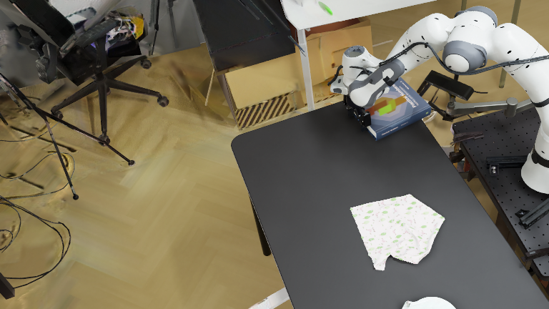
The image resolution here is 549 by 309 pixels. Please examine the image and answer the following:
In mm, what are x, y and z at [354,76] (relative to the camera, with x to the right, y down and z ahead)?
(270, -262, 2136)

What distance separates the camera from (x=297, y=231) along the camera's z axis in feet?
6.878

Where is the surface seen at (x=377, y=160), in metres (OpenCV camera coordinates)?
(0.364, 0.021, 2.247)

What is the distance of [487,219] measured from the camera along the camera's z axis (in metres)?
2.035

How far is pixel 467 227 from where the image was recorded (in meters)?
2.024

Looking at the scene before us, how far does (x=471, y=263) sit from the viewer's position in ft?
6.367

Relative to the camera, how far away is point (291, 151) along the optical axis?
2323mm

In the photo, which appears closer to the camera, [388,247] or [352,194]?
[388,247]

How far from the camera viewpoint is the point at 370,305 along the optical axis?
1893 mm

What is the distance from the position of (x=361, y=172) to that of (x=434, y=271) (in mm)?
445

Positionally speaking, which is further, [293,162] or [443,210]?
[293,162]

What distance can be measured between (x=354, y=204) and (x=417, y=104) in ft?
1.575

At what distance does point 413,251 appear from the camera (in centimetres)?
197.9

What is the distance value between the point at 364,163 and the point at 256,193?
1.302 ft

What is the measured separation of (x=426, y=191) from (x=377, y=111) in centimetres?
37.3

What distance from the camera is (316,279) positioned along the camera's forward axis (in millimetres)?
1973

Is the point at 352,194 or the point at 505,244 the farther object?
the point at 352,194
